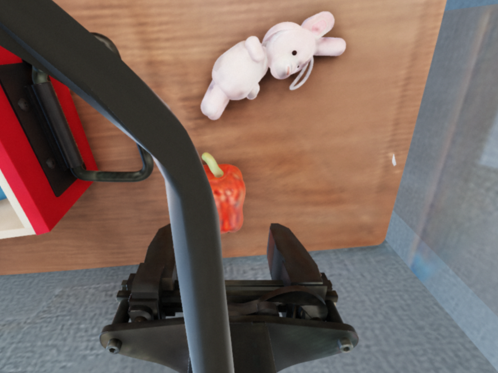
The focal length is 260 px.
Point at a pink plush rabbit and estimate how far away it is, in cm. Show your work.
Position in the image: (234, 75)
Edges: (205, 93), (329, 37)
Span in the image = √((329 − 205)² + (93 − 37)²) = 136 px
Actual span ≈ 9.5 cm
Distance = focal length × actual span ÷ span in the image = 260 × 9.5 ÷ 136 = 18.2 cm
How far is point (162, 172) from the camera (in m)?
0.023
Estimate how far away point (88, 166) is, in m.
0.227
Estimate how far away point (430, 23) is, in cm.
19.1
